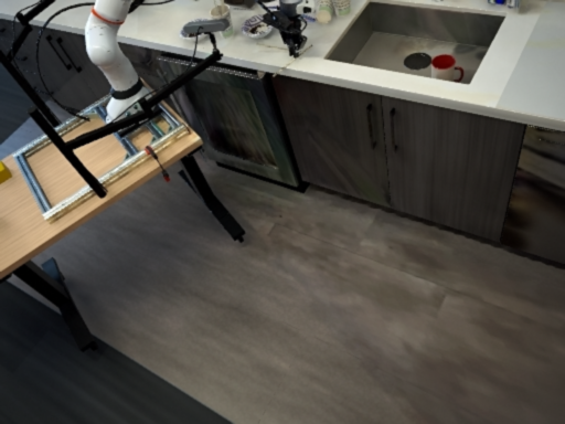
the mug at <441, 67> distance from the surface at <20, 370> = 2.4 m
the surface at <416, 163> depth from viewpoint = 2.0 m
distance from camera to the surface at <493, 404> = 1.9 m
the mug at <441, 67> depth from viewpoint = 1.9 m
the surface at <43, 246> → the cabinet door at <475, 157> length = 1.6 m
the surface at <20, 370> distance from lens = 2.4 m
